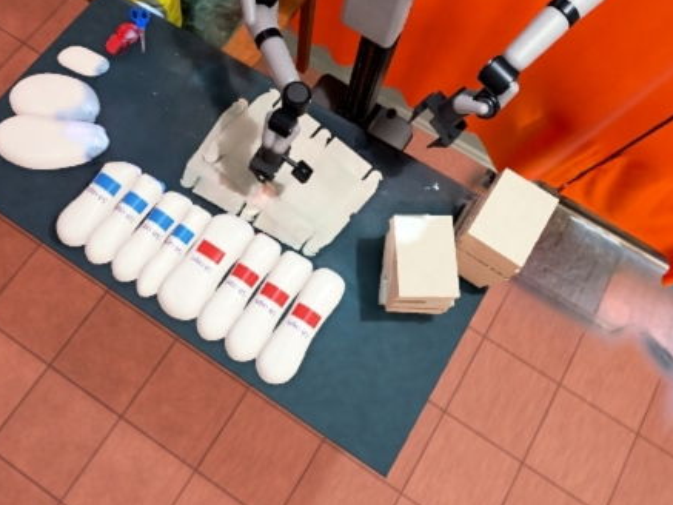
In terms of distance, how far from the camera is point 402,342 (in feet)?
4.548

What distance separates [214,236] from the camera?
1325mm

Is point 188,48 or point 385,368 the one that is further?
point 188,48

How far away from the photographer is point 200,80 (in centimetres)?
150.0

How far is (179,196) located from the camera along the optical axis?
1352 millimetres

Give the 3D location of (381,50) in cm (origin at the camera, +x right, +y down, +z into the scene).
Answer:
(14.0, -64.4, 168.2)

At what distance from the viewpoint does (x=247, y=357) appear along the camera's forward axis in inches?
50.81

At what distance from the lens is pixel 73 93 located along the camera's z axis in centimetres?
139.5

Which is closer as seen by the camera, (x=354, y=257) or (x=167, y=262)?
(x=167, y=262)

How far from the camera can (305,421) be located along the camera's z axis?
4.304 ft

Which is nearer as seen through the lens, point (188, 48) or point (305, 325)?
point (305, 325)

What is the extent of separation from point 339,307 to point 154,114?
74.4cm

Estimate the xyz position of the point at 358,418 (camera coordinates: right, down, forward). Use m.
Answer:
(0.050, 0.403, 1.328)

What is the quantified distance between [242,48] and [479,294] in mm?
1081

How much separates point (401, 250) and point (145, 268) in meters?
0.623

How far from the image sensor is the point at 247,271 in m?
1.315

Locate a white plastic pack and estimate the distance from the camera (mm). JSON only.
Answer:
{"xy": [63, 93], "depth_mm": 1391}

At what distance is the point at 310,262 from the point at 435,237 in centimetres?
32.3
